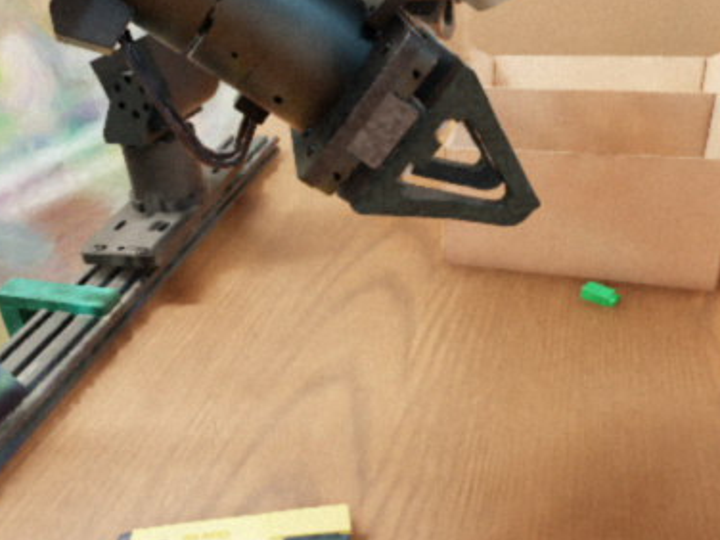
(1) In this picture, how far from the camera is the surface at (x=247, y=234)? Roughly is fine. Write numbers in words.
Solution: Sixty-four centimetres.
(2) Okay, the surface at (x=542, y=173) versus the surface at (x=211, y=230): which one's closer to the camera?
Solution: The surface at (x=542, y=173).
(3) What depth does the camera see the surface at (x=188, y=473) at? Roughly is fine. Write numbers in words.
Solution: Forty centimetres.
